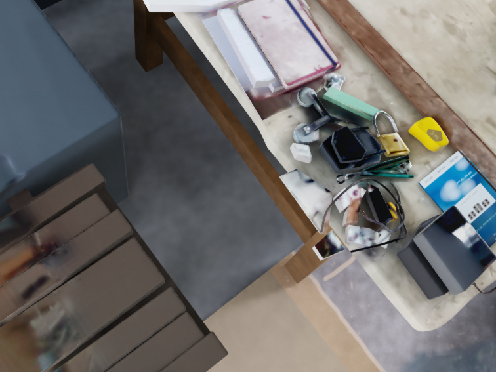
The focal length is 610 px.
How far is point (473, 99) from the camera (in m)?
1.266
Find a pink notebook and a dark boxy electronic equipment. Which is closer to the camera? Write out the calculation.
Pink notebook: pixel (275, 17), depth ≈ 124.2 cm
Dark boxy electronic equipment: pixel (456, 262), depth ≈ 100.8 cm
Compare the depths: 100.8 < 124.2
Closer: dark boxy electronic equipment
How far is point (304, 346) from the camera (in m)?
1.819
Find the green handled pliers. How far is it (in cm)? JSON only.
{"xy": [401, 170], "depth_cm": 117.1}
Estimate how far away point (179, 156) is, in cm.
200.8
